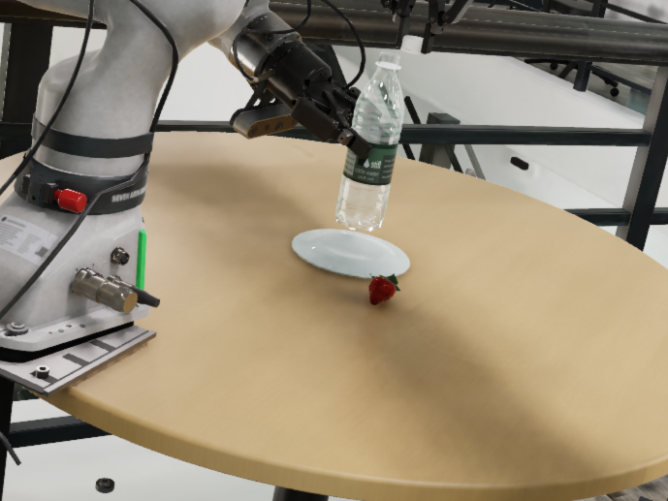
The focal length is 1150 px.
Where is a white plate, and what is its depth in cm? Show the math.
Location: (356, 254)
Endpoints: (292, 242), (409, 265)
Size in the image = sqrt((409 - 292)^2 + (265 - 242)^2) = 119 px
Actual size: about 15.6 cm
Depth = focal length * actual size / size in the image = 1150 * 15.6 / 119 = 150.8 cm
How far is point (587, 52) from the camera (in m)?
2.271
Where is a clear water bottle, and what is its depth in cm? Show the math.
Location: (388, 109)
Endpoints: (357, 229), (390, 52)
Size in the image = sqrt((390 - 357)^2 + (229 - 52)^2) = 180 px
Actual size: about 22.7 cm
Depth = focal length * actual size / size in the image = 1150 * 22.7 / 180 = 145.0 cm
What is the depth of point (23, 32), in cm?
168.9
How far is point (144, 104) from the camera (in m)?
1.106
